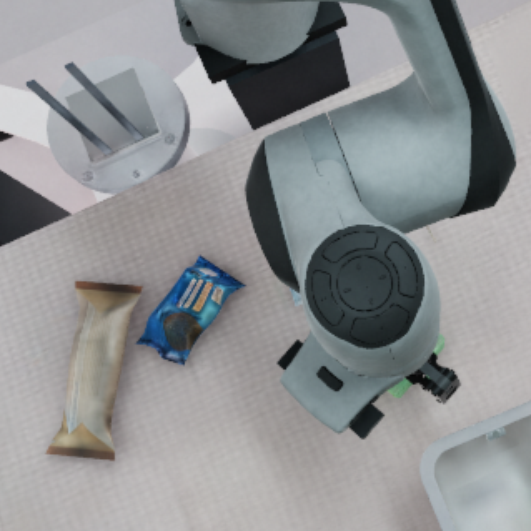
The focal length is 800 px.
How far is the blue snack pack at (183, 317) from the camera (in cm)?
86.2
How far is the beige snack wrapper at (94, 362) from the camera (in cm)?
84.5
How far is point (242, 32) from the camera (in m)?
0.856
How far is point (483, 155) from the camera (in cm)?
50.2
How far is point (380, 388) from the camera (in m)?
0.583
